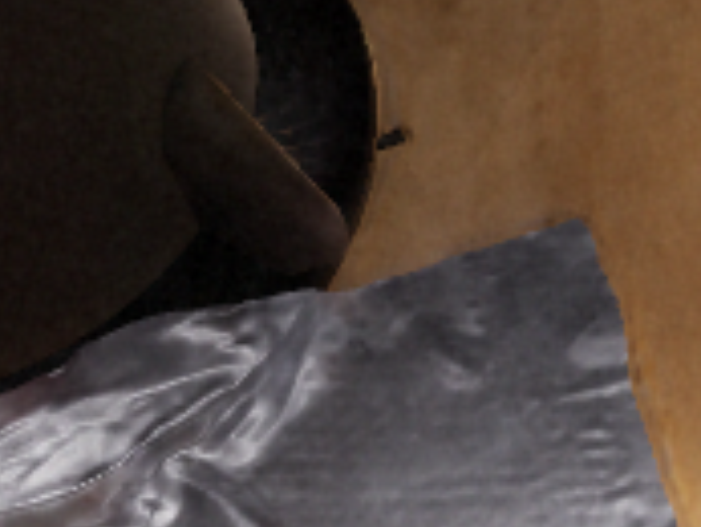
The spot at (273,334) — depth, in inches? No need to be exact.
In this image, the depth of the spot at (273,334) is roughly 10 inches.

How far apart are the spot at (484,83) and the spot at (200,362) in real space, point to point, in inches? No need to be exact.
The actual distance between the spot at (484,83) and the spot at (200,362) is close to 2 inches.

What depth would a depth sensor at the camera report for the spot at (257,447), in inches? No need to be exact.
In this image, the depth of the spot at (257,447) is roughly 10 inches.

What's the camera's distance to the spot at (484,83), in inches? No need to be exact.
From the viewpoint of this photo, the spot at (484,83) is 11 inches away.

